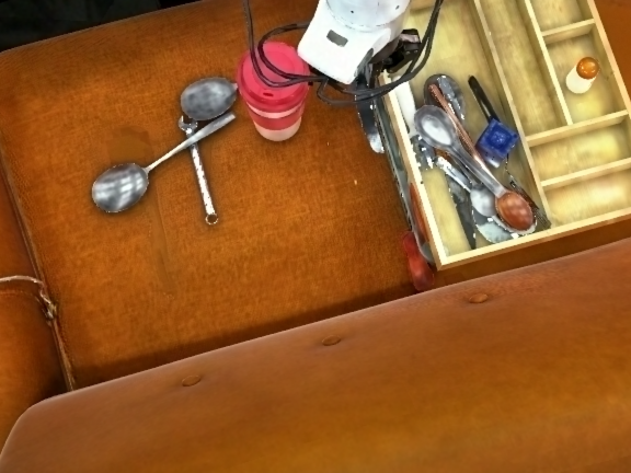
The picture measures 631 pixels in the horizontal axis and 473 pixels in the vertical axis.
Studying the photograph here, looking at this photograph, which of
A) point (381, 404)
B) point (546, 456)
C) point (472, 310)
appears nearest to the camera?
point (546, 456)

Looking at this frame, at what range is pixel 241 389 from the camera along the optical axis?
105.3 cm

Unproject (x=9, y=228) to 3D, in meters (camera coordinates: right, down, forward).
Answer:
(-0.431, -0.012, 1.373)

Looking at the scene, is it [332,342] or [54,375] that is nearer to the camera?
[332,342]

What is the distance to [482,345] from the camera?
1025 mm

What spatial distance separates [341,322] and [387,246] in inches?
8.85

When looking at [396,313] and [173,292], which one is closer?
[396,313]

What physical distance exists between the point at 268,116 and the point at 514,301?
0.41m

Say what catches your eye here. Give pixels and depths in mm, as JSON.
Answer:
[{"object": "brown utensil", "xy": [517, 216], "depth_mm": 1245}, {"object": "silver combination wrench", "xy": [197, 157], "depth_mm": 1402}, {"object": "spoon", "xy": [428, 119], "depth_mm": 1276}]

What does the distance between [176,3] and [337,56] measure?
0.70 m

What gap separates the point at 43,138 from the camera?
4.631 ft

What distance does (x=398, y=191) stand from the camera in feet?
4.60

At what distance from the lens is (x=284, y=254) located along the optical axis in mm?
1378

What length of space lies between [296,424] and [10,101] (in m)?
0.75

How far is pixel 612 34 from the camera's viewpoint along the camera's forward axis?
4.794ft

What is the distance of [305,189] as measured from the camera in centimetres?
139.9

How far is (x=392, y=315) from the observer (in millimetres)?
1160

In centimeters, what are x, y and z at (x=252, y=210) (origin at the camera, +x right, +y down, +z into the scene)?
(-9.0, -3.7, 139.1)
